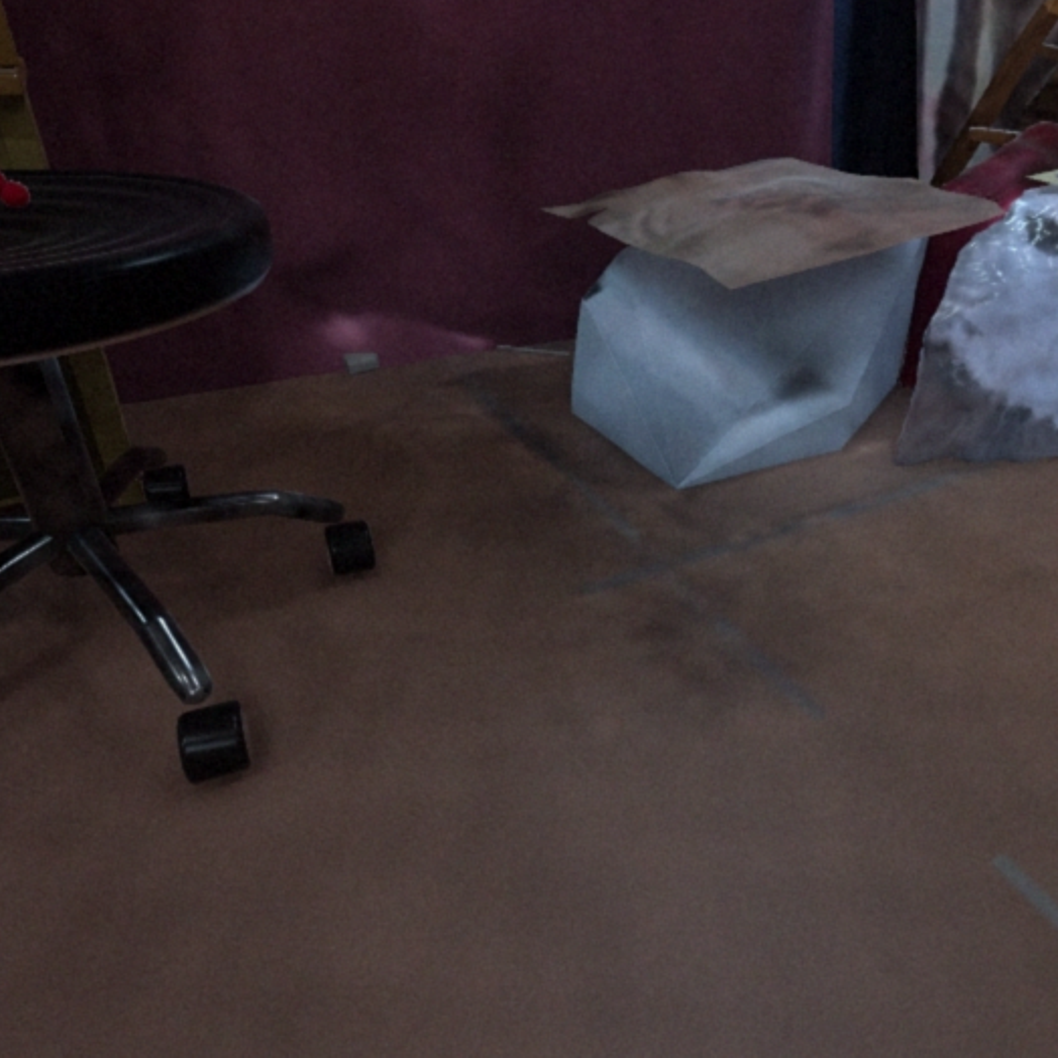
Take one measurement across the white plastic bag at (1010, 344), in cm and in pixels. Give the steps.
Actual span ≈ 28.0 cm
Opposite edges: (1006, 212), (1014, 461)
Apparent span = √((1014 − 1006)² + (461 − 212)²) = 249 px
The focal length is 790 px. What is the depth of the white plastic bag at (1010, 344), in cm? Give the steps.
Distance from the camera = focal length × actual span ÷ apparent span = 790 × 28.0 ÷ 249 = 88.8 cm
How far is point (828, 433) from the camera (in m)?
0.906
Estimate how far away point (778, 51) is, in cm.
115.7
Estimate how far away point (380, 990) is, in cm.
39.6
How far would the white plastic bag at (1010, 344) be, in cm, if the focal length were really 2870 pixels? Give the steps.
Distance from the camera = focal length × actual span ÷ apparent span = 2870 × 28.0 ÷ 249 = 322.7 cm
